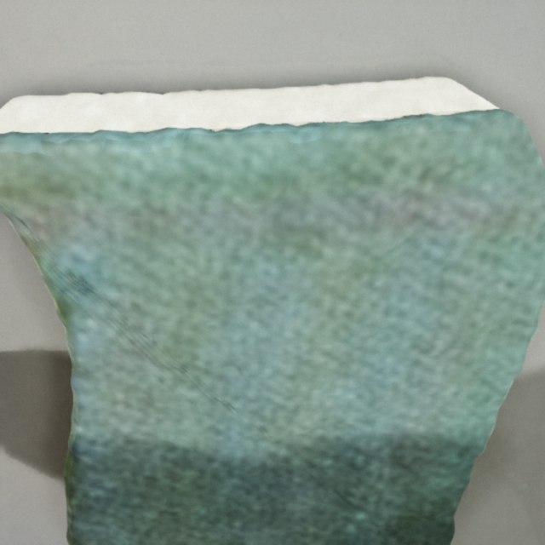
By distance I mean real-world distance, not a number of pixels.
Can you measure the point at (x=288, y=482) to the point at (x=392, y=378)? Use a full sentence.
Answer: The real-world distance between the point at (x=288, y=482) and the point at (x=392, y=378) is approximately 2.8 cm.
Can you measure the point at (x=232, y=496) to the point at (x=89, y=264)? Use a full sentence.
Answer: The real-world distance between the point at (x=232, y=496) and the point at (x=89, y=264) is approximately 5.2 cm.
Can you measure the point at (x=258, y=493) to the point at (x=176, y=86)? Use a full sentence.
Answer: The real-world distance between the point at (x=258, y=493) and the point at (x=176, y=86) is approximately 7.2 cm.
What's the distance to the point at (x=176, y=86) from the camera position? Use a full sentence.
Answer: The point at (x=176, y=86) appears at a camera distance of 9.7 cm.
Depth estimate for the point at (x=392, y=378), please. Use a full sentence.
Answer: The z-distance from the camera to the point at (x=392, y=378) is 9.4 cm.
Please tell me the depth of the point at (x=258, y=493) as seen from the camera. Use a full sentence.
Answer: The distance between the lens and the point at (x=258, y=493) is 10.6 cm.
